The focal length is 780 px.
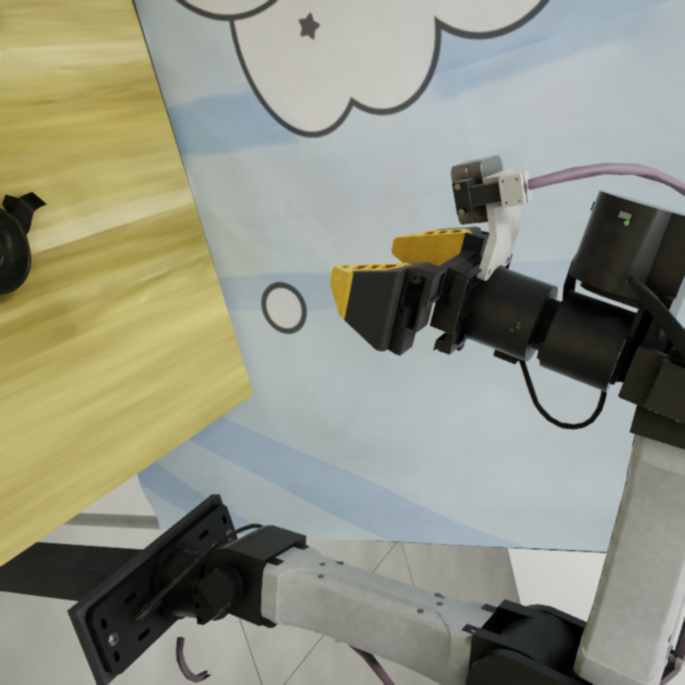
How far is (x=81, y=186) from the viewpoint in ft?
2.439

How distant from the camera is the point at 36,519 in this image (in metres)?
0.670

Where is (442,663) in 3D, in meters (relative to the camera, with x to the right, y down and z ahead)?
(0.076, 0.244, 0.595)

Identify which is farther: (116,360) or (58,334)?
(116,360)

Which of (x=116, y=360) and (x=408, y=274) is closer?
(x=408, y=274)

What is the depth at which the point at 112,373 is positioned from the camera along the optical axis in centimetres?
75.4

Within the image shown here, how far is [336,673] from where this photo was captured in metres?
2.280

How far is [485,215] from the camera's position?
53.3cm

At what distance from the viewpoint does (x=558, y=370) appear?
20.99 inches

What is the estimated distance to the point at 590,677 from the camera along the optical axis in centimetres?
53.4

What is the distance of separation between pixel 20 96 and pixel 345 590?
515 millimetres

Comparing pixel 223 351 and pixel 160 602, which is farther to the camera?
pixel 223 351

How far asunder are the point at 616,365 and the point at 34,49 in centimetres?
57.6

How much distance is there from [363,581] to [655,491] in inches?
10.31

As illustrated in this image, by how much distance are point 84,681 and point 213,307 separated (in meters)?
1.052

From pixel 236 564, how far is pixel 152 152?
1.419 feet

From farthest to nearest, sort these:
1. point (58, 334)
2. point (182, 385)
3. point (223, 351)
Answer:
point (223, 351) → point (182, 385) → point (58, 334)

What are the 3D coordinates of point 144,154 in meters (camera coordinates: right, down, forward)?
(-0.207, -0.196, 0.815)

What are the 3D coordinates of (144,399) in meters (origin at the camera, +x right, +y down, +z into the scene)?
(-0.199, 0.057, 0.784)

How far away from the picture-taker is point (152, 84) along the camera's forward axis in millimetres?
835

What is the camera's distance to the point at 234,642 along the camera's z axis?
1.931 metres

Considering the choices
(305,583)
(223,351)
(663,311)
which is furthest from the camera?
(223,351)

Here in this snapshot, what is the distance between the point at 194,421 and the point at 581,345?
1.520 feet
